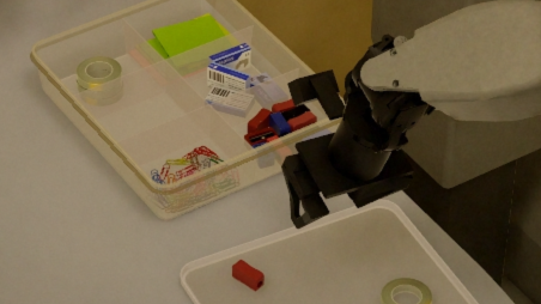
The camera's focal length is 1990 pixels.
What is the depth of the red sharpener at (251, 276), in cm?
199.0
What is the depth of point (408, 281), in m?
2.03
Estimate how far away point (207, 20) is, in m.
2.36
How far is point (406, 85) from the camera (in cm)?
179.4
